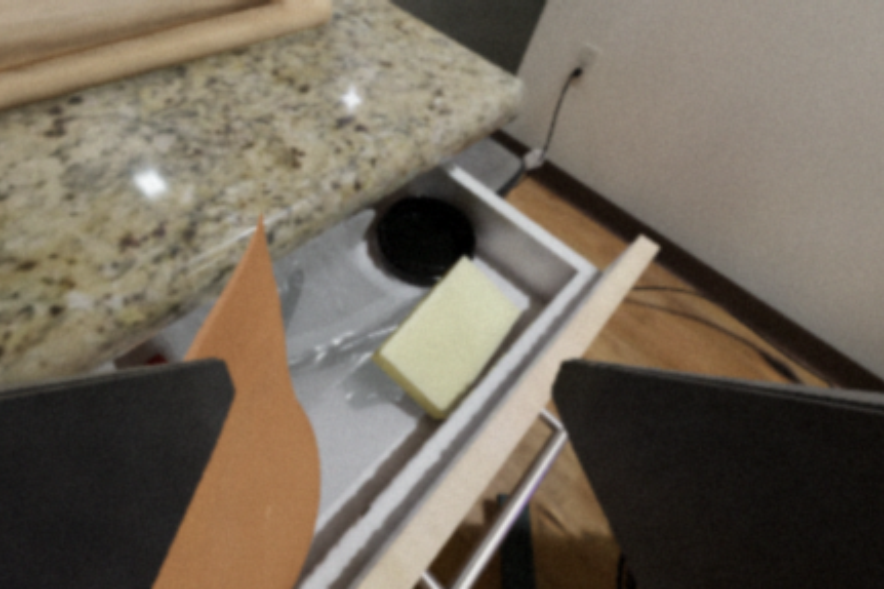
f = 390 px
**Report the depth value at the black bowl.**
approx. 0.38 m

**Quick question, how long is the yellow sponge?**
approx. 0.11 m

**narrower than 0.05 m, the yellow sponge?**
no

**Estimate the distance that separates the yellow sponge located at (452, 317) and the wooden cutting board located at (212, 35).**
approx. 0.27 m

